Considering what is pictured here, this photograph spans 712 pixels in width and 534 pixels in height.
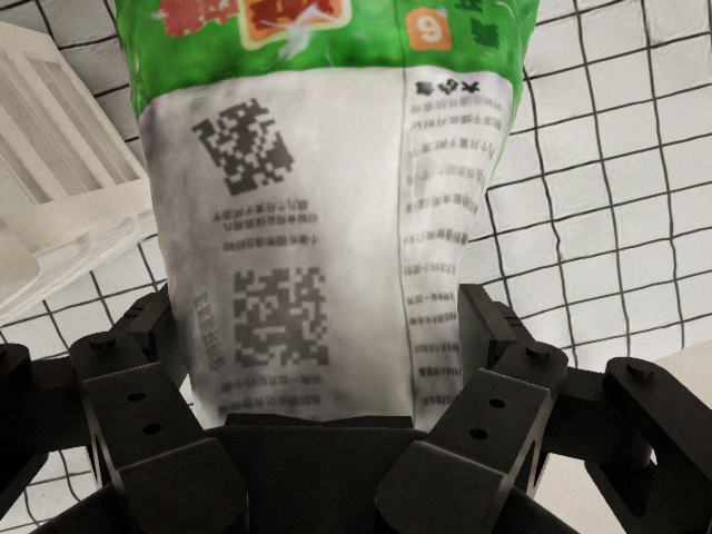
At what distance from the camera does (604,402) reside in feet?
0.34

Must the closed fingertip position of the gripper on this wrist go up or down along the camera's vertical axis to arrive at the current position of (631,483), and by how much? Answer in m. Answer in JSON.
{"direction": "down", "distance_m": 0.029}

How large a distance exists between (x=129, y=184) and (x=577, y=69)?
34.7 cm

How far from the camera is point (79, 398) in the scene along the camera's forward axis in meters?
0.10

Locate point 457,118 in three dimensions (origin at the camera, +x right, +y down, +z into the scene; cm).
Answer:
(2.1, -3.1, 11.1)

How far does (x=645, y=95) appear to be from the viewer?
1.351 feet

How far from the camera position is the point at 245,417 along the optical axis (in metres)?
0.09

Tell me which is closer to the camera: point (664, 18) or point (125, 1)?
point (125, 1)

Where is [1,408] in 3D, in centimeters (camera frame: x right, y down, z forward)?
(-6.5, 2.6, 9.8)

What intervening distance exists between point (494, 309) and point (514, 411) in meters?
0.05

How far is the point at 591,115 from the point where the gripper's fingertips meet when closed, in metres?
0.35

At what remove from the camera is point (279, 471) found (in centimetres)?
7.6

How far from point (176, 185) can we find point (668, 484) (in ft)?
0.36

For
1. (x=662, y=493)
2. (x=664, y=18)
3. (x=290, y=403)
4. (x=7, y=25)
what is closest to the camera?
(x=662, y=493)

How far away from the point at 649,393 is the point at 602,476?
0.02 m

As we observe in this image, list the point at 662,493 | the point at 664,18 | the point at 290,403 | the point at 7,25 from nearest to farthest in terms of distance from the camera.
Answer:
the point at 662,493
the point at 290,403
the point at 7,25
the point at 664,18

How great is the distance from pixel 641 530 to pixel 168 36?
13.5 cm

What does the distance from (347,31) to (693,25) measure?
0.40m

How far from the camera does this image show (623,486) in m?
0.10

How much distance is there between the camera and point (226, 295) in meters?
0.11

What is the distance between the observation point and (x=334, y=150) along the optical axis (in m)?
0.11

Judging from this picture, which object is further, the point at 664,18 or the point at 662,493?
the point at 664,18

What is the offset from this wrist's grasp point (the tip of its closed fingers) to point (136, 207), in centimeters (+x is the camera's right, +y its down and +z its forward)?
(-14.8, -5.5, 22.5)

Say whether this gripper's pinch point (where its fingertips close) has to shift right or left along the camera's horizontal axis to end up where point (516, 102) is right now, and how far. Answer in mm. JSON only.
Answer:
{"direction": "right", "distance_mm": 44}

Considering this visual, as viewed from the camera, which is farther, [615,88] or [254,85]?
[615,88]

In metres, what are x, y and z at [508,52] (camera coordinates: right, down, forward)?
(0.034, -0.047, 0.117)

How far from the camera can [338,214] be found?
0.11 m
